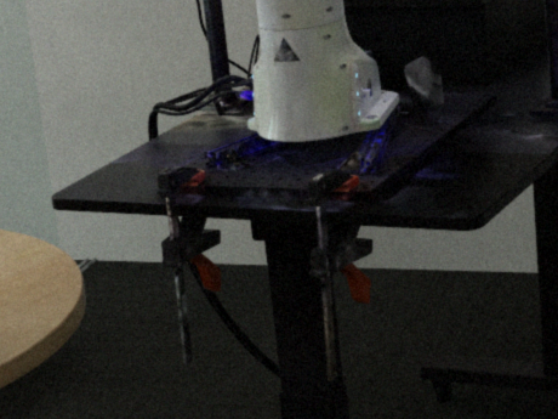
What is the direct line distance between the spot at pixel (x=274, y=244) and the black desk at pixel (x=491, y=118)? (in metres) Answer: 0.38
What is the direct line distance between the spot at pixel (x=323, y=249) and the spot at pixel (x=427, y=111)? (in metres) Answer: 0.43
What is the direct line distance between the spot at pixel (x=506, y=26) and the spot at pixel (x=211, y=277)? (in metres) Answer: 0.66
